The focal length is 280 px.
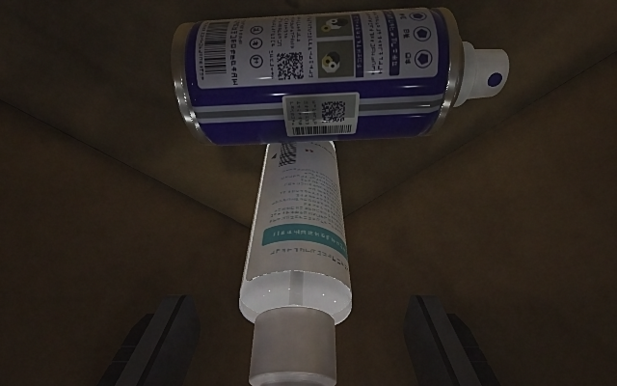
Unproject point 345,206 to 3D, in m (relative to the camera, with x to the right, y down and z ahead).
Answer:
(0.026, 0.010, 0.193)

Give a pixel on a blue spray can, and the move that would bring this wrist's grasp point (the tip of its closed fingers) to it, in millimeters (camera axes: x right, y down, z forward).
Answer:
(402, 73), offset (31, -76, -11)

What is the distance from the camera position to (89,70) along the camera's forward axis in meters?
0.127

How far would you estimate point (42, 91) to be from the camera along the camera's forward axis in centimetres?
13.4

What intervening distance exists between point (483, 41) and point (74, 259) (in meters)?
0.204

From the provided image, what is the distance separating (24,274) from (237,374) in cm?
10.7

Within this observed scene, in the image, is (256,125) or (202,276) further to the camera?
(202,276)

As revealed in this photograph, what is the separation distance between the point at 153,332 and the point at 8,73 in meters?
0.144

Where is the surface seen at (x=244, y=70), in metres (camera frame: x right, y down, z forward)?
(-0.020, -0.038, 0.086)

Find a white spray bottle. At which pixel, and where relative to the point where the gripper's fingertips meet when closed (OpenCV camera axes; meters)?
(311, 260), offset (0.003, -0.018, -0.008)

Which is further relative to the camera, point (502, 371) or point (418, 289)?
point (418, 289)

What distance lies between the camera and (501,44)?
0.391ft

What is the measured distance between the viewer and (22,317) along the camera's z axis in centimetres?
10.5

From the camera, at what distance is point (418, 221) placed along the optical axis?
15.3 centimetres

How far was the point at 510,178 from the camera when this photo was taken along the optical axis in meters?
0.127

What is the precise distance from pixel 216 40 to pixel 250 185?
0.334ft

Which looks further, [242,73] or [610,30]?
[610,30]

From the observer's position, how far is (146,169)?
0.555ft

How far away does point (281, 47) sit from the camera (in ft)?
0.281
